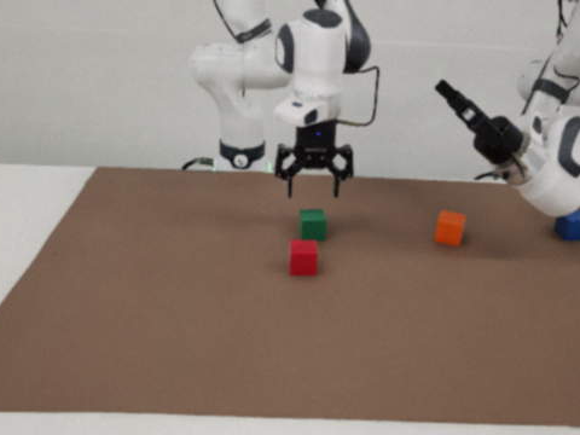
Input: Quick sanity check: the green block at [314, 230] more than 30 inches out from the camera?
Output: Yes
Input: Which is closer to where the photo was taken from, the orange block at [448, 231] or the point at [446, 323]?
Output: The point at [446, 323]
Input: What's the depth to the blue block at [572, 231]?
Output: Roughly 50.4 inches
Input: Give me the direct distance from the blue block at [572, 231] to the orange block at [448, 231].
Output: Roughly 10.3 inches
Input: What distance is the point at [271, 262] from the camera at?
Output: Roughly 46.9 inches
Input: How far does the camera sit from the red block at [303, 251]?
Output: Roughly 44.6 inches
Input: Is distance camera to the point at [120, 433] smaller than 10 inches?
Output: No
